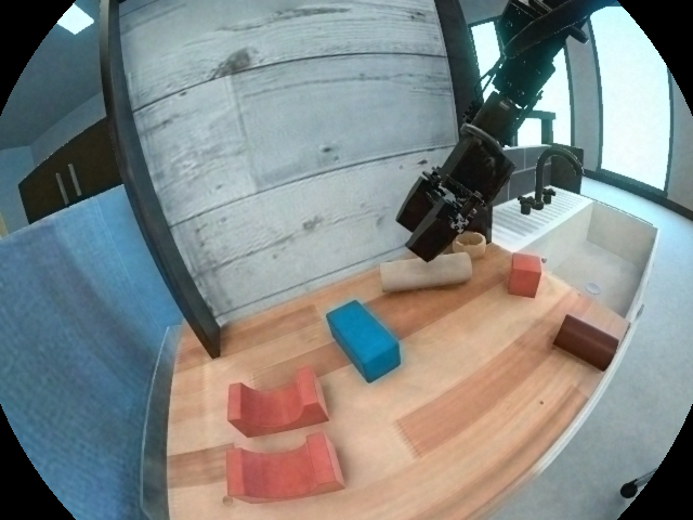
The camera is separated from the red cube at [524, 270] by 190 mm.
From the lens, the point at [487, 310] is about 203 mm away.
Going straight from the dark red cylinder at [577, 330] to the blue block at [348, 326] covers 173 mm.
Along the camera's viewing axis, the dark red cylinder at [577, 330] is 126 mm out.
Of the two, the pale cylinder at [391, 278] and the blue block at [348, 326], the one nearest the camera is the blue block.
